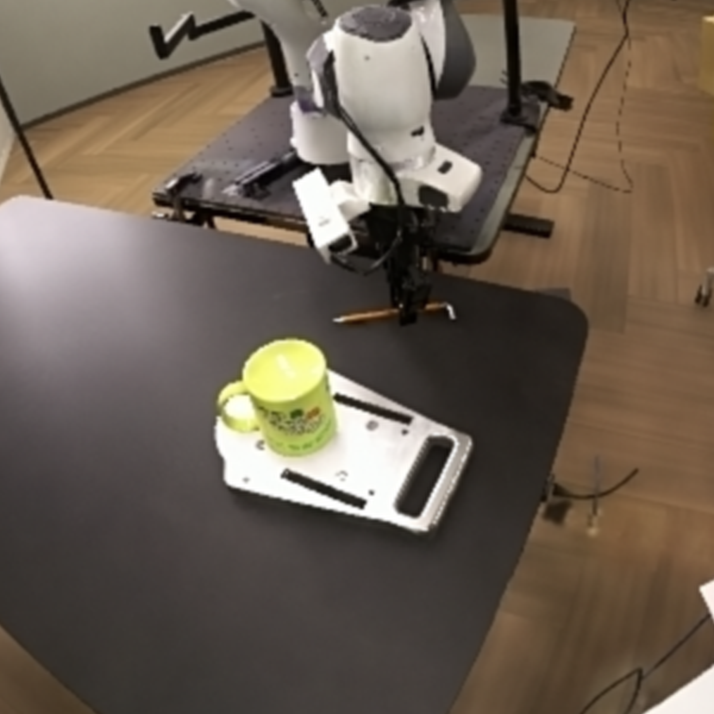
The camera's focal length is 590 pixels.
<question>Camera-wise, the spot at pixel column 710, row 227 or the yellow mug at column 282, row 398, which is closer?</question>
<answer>yellow mug at column 282, row 398</answer>
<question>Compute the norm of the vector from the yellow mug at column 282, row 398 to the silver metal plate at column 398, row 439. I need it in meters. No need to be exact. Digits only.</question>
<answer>0.14</answer>
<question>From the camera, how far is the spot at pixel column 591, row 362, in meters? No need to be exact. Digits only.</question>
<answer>1.66</answer>
